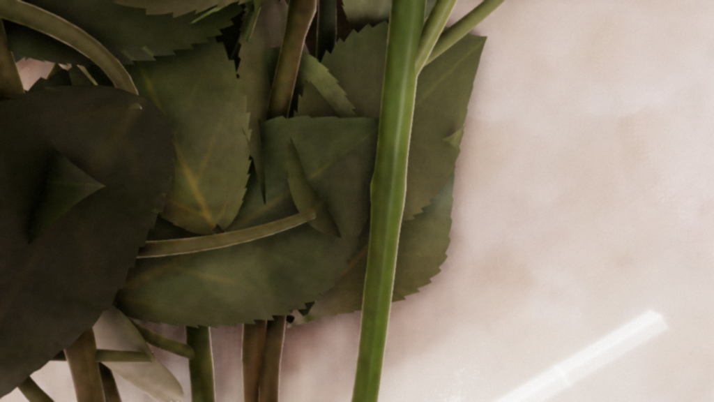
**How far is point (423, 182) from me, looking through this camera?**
9.7cm

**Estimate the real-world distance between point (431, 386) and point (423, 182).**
5.5cm

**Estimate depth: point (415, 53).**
6.0cm

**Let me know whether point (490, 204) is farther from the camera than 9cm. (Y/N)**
Y

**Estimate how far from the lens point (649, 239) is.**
11.7cm

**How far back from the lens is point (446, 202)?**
11.0cm

